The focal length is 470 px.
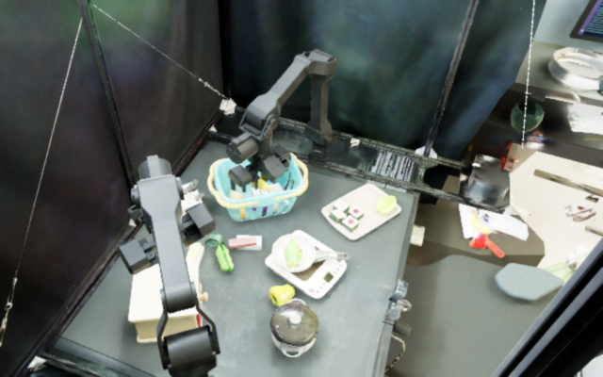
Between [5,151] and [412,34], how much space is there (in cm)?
108.6

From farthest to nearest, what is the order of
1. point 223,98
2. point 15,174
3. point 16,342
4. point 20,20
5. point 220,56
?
point 223,98
point 220,56
point 16,342
point 15,174
point 20,20

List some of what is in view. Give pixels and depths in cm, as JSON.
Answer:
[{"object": "toy salmon", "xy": [248, 241], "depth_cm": 130.2}, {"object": "lidded cooking pot", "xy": [286, 352], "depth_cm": 106.8}, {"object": "tray", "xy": [370, 195], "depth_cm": 150.1}]

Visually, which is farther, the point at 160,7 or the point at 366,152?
the point at 366,152

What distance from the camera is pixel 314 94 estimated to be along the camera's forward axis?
138.6cm

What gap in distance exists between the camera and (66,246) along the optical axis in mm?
1080

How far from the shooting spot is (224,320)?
1.162 m

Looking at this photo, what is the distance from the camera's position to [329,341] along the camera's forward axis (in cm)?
114.0

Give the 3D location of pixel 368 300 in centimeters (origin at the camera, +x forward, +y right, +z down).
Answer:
(123.0, 17.6, 29.1)

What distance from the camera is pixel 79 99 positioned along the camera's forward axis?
0.994 meters

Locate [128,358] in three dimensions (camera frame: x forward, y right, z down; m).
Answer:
(1.079, -0.396, 0.389)

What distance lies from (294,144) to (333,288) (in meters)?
0.602

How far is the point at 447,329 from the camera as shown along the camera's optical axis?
1429 mm

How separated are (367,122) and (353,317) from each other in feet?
2.571

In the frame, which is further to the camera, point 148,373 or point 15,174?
point 148,373

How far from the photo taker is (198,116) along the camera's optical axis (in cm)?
158.2

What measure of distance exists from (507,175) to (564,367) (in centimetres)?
137.0

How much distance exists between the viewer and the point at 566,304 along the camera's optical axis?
0.209 m
